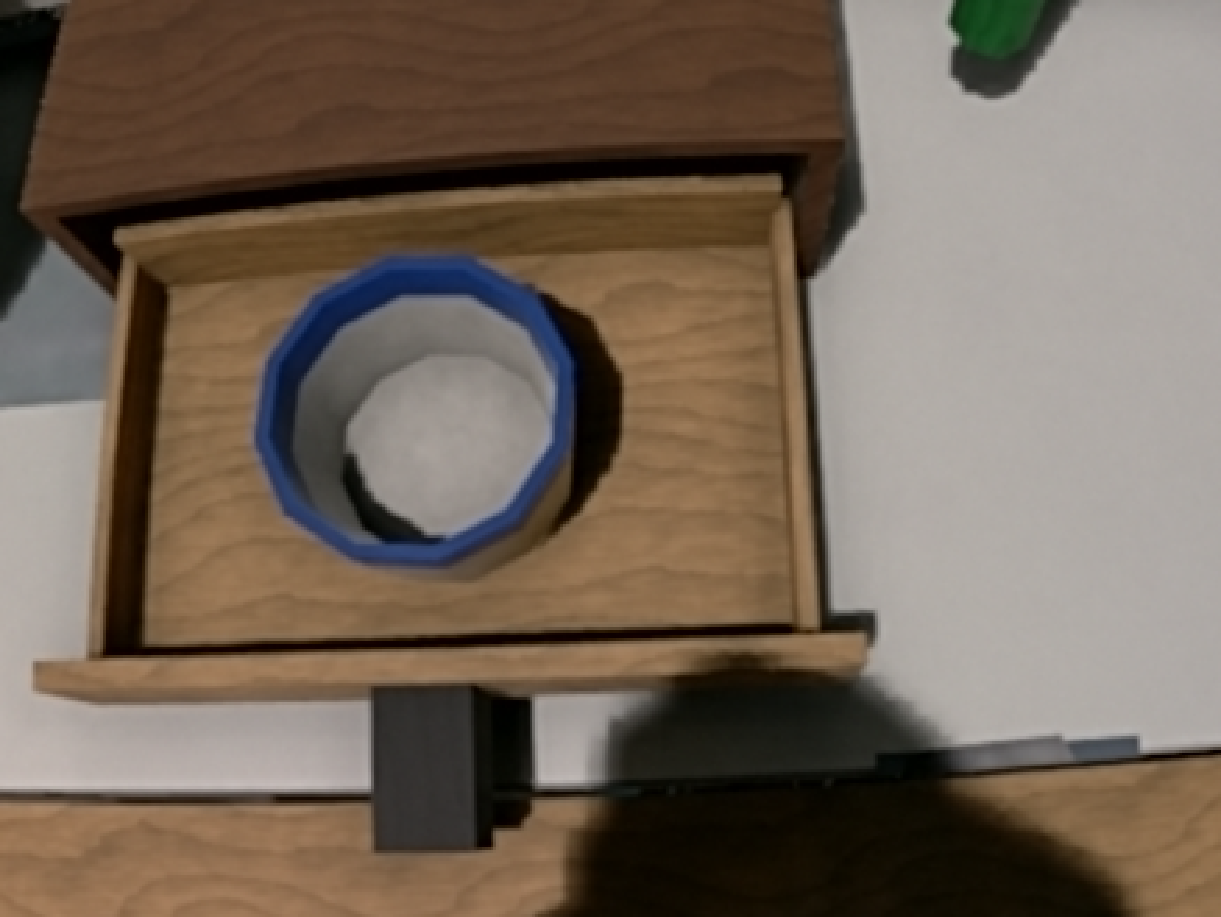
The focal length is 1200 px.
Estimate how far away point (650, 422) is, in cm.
20.1
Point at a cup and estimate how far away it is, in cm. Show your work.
Location: (425, 441)
Edges: (413, 256), (413, 579)
Size in pixels = 579 - 256 = 323 px
Actual size ≈ 4.9 cm
Depth = focal length · actual size / size in pixels = 1200 · 4.9 / 323 = 18.2 cm
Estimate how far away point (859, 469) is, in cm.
21.0
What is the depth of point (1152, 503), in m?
0.210
